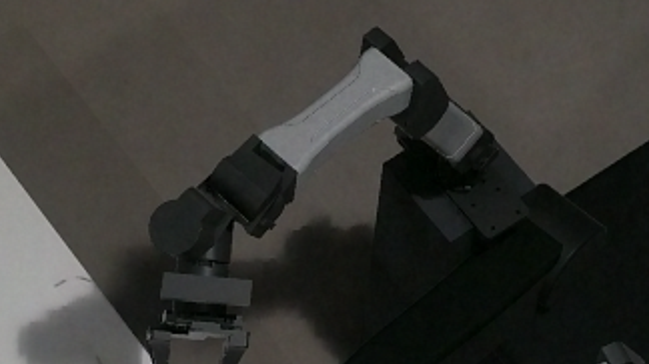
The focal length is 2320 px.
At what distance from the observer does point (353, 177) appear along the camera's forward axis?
12.116ft

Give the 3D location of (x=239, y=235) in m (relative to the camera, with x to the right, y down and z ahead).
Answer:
(-0.134, 0.083, 3.632)

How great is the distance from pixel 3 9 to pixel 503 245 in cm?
119.9

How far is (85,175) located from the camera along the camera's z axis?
3675 millimetres

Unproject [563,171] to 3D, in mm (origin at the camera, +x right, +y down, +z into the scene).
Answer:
(382, -17, 3714)

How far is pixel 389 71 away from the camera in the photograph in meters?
2.506

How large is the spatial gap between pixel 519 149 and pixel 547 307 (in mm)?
730

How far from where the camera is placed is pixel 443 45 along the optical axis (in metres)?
3.825

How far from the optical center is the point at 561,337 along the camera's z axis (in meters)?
3.050

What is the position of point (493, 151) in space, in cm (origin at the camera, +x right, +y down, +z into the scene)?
(20.7, -3.8, 284.6)

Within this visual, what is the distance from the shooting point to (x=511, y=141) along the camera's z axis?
373.8 centimetres

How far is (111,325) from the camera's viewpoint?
270.8 centimetres

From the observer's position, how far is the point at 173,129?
3724mm

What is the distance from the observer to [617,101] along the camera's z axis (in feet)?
12.414

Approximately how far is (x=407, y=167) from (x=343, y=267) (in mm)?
671

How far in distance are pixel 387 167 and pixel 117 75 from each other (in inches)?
36.38
